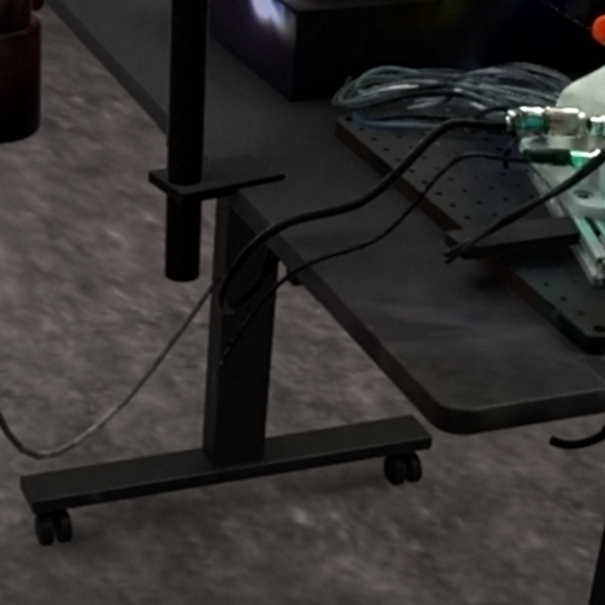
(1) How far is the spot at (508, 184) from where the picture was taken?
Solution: 4.9 feet
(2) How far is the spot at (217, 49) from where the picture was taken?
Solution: 5.9 feet
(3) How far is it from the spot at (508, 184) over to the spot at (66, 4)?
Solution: 2.1 feet
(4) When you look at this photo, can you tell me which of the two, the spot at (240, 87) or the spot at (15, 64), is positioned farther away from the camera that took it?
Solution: the spot at (240, 87)
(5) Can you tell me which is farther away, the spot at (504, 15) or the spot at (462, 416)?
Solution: the spot at (504, 15)
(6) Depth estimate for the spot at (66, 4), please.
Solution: 6.3 feet
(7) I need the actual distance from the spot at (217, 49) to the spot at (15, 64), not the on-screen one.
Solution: 3.6 feet
